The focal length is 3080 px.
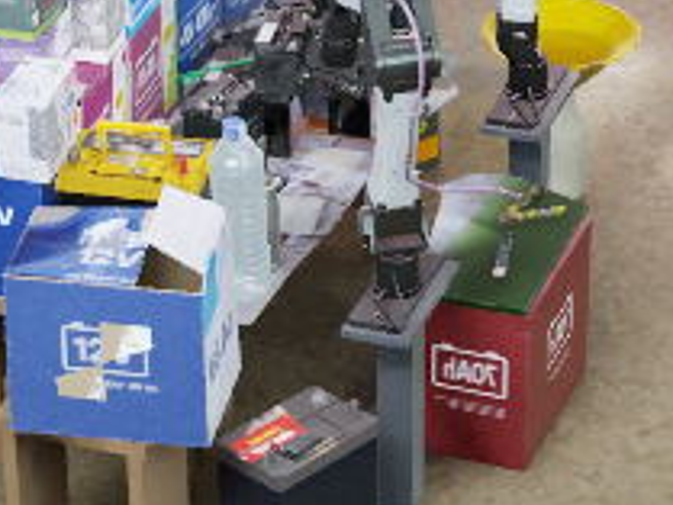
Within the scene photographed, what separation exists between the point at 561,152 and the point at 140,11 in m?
0.967

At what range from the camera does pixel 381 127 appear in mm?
4120

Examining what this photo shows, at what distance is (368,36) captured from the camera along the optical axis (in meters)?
4.038

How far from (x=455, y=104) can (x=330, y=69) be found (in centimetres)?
118.1

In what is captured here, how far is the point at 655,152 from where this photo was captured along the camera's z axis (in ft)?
17.599

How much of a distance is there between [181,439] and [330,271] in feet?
3.248

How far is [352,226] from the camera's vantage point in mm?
5150

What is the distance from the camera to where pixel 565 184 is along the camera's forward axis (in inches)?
204.18

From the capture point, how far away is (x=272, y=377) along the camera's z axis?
4.748 m

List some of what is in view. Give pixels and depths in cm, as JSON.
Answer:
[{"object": "car battery", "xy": [297, 455], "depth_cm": 418.4}, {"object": "red carton", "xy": [468, 397], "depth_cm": 449.2}, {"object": "large blue carton", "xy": [133, 310], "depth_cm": 399.1}]

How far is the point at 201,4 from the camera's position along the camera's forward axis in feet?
15.652

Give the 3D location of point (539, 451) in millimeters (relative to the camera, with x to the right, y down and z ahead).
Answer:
(301, 296, 4568)

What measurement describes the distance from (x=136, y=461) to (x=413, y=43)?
669mm

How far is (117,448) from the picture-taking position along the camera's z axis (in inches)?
161.47

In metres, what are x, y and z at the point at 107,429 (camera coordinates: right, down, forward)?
(-0.304, 0.235, 4.090)
